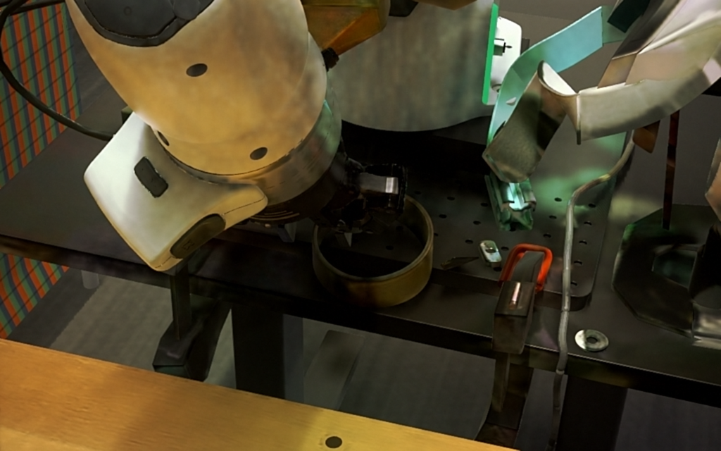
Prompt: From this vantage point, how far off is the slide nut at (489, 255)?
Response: 716 mm

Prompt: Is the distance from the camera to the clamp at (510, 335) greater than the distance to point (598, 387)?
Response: Nope

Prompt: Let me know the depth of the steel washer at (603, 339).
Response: 671 mm

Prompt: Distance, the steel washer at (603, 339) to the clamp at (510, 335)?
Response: 76 mm

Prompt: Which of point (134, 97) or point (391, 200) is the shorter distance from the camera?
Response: Point (134, 97)

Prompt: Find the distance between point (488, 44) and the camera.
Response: 768 mm

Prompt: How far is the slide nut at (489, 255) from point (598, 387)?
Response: 554 mm

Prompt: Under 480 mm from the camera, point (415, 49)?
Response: Nope

